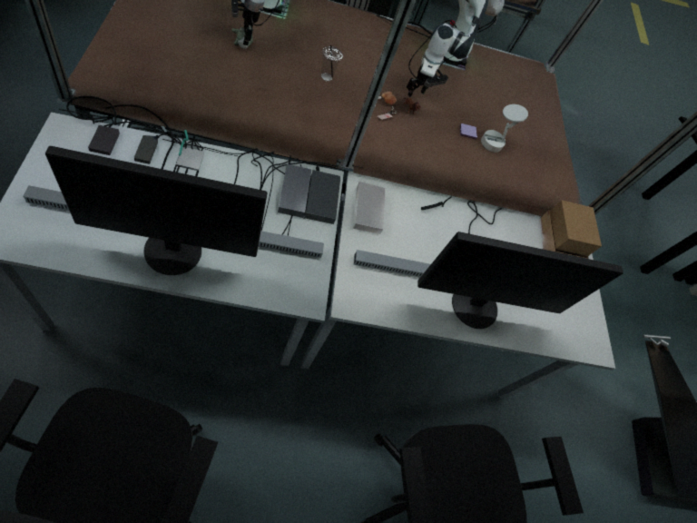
The carton at (580, 220) lies at roughly 7 feet from the camera.
Along the camera's viewing axis, point (211, 375) is 8 feet out.
From the lens, the white round stand at (491, 143) is about 8 feet away.
In the real scene, the white round stand at (491, 143) and the carton at (580, 220) are separated by 2 feet, point to point.
Of point (388, 266) and point (389, 146), the camera is farther from point (389, 146).
The segment joining point (388, 266) and point (186, 466) has a length of 3 feet.
The camera is separated from point (162, 399) by 7 feet.
Seen from the camera, point (128, 88) lies at a depth of 7 feet.
